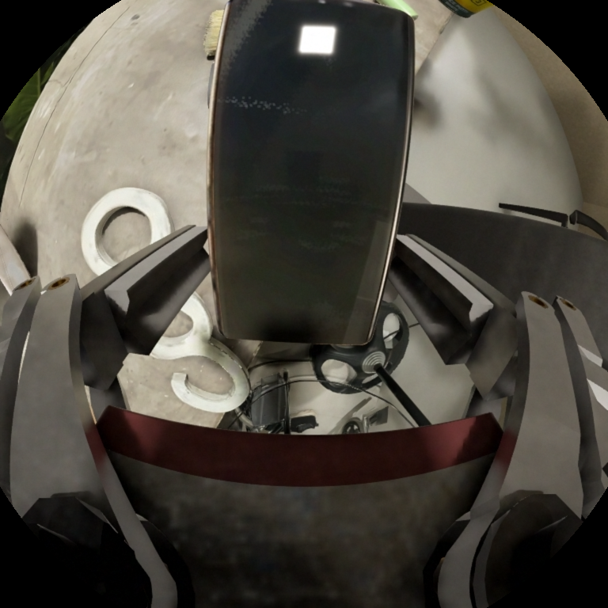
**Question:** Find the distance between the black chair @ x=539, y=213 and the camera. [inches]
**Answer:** 27.5 inches.

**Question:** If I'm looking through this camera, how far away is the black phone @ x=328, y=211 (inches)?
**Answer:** 3.4 inches.

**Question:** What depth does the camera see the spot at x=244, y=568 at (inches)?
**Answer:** 0.4 inches.

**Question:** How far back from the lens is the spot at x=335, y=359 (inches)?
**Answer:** 36.8 inches.

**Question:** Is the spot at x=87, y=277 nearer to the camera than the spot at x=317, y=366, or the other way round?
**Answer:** The spot at x=87, y=277.

